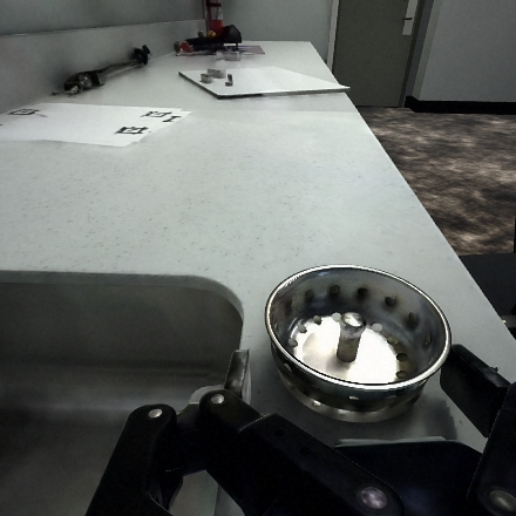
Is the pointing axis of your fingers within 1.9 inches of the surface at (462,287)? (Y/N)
N
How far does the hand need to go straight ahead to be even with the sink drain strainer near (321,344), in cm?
About 1.2 centimeters
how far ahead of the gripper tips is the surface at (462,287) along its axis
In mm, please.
About 65 millimeters
